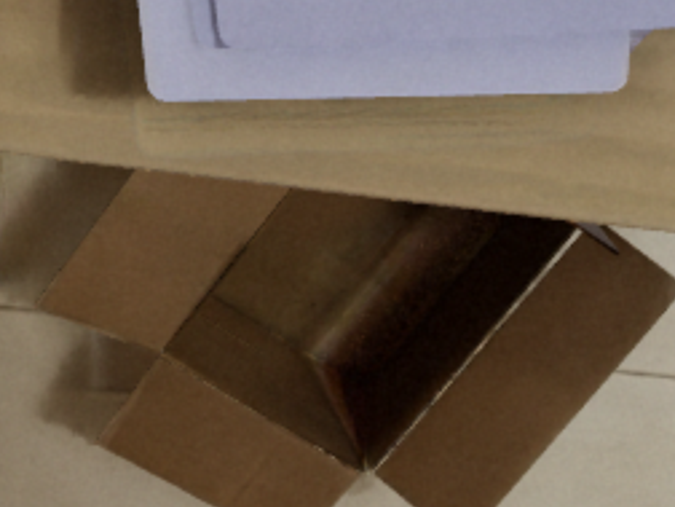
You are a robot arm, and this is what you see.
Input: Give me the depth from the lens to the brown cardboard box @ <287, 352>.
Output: ~40 in
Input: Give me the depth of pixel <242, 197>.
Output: ~32 in
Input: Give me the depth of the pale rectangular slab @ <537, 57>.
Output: ~7 in
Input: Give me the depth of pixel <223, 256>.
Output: ~33 in
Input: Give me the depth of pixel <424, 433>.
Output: ~35 in
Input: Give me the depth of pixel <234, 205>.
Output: ~32 in
